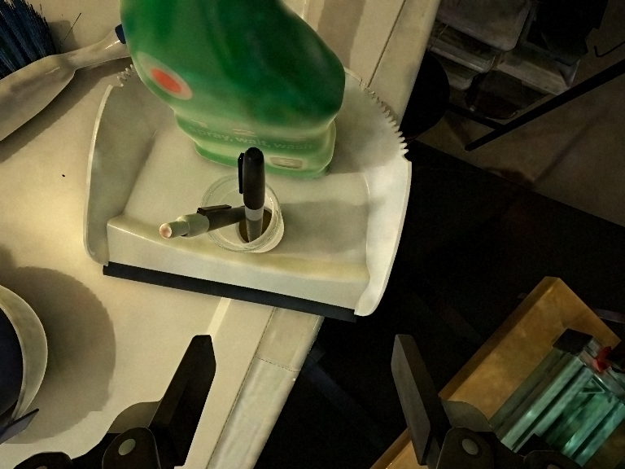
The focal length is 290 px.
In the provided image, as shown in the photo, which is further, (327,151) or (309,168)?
(309,168)

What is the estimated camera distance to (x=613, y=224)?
1419 millimetres

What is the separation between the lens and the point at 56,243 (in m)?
0.253

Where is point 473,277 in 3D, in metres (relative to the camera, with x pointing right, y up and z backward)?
(0.749, -0.199, -1.353)

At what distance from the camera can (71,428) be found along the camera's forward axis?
0.248 metres

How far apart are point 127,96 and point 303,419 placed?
1.389 meters

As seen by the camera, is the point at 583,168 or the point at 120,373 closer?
the point at 120,373

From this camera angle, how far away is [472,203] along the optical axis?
1366 millimetres

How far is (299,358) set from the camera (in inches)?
10.41

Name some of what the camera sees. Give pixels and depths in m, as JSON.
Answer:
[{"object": "pen", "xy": [202, 216], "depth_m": 0.137}, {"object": "marker", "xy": [255, 225], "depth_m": 0.196}, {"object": "white bowl", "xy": [34, 335], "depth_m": 0.213}]

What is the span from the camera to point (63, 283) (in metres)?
0.252

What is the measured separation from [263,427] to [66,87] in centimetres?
35.0

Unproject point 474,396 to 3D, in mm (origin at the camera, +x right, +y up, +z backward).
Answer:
(255, -257, -459)

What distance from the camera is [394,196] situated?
0.796 feet

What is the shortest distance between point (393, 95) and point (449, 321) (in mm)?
1186

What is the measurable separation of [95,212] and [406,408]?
0.851 ft

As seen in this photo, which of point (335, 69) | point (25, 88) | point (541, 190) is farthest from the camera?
point (541, 190)

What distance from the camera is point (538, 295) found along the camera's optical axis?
480 mm
